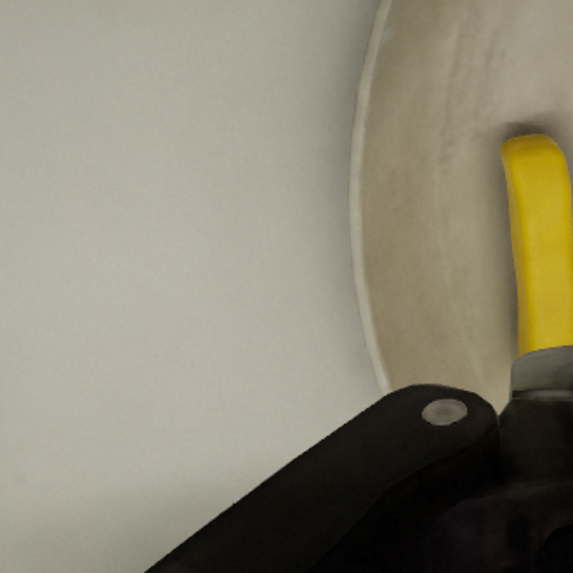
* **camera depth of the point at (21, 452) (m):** 0.31
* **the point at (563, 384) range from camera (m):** 0.13
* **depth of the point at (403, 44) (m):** 0.23
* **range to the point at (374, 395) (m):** 0.29
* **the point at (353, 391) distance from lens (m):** 0.29
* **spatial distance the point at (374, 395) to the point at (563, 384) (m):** 0.16
